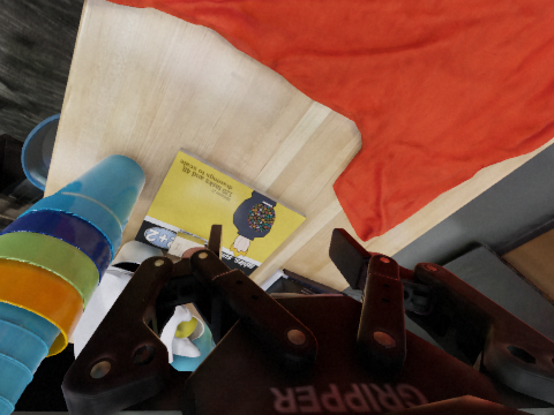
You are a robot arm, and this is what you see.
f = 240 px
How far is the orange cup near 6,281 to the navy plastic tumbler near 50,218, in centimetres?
6.2
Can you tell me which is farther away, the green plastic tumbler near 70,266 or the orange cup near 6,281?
green plastic tumbler
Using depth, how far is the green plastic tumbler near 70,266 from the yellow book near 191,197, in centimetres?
19.9
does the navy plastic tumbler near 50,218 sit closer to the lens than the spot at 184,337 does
yes
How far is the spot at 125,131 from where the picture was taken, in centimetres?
29.1
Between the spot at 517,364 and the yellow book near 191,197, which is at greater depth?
yellow book near 191,197
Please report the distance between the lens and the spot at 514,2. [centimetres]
28.6
